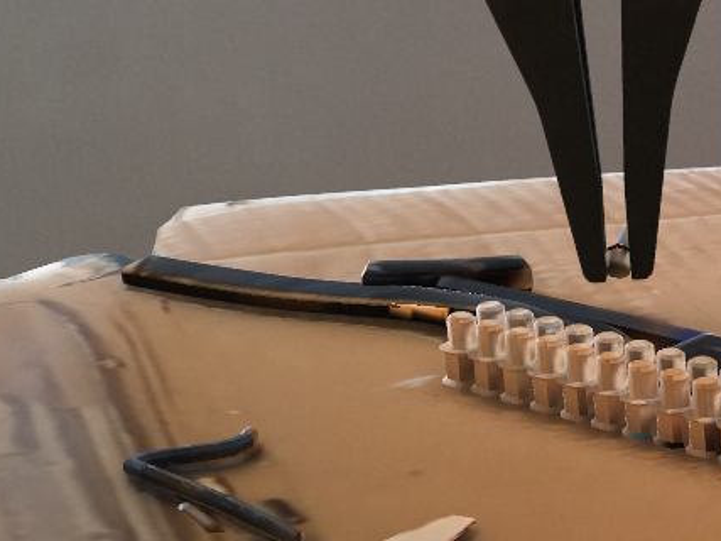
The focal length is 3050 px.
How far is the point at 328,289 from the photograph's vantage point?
0.754 meters

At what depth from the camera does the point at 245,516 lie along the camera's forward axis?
624 millimetres

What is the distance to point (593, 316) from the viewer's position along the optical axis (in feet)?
2.375

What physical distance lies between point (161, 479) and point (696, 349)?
0.435 ft

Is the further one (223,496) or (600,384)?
(600,384)

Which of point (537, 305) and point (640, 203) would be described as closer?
point (640, 203)

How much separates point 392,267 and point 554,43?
27.5cm

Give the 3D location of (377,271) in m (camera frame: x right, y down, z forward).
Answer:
(0.004, 0.000, 0.756)

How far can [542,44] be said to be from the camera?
0.487m

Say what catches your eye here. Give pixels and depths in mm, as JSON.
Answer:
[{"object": "bent rod", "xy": [135, 467], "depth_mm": 642}]

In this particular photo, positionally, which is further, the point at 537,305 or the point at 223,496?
the point at 537,305

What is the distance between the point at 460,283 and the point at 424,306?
0.015 metres

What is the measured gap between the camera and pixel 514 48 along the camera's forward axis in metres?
0.488

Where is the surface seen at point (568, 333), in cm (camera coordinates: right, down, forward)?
(4.7, 1.4, 68.9)

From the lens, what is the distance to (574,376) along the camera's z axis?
26.65 inches

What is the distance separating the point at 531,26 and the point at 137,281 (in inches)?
11.90

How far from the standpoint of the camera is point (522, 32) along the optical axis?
487 mm

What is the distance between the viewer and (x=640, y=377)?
0.664m
